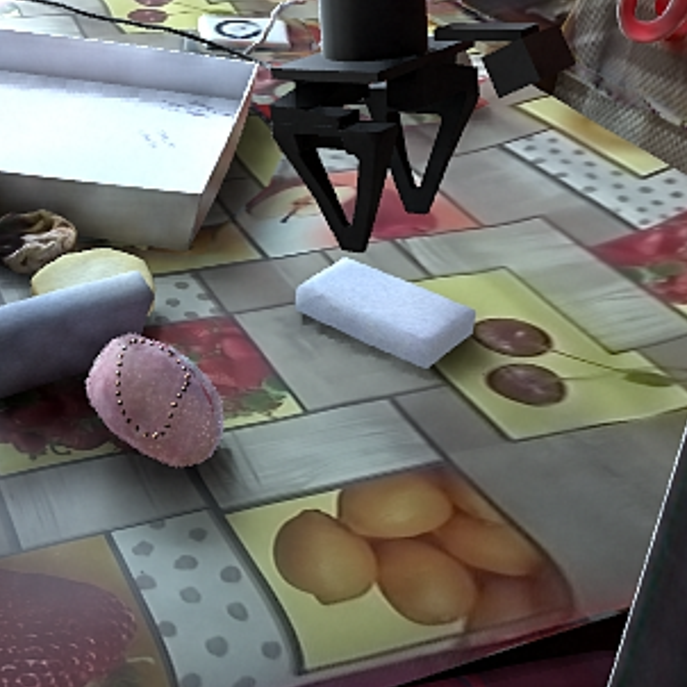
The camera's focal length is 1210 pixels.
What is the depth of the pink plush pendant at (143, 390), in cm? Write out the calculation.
True span: about 6.7 cm
Endpoints: (96, 359), (218, 440)
Span in pixels = sqrt((218 - 96)^2 + (440 - 359)^2) = 146 px
Distance from the camera = focal length * true span / span in pixels = 1210 * 6.7 / 146 = 55.5 cm
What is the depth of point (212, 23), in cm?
111.1
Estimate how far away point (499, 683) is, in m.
0.465
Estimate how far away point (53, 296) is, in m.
0.593
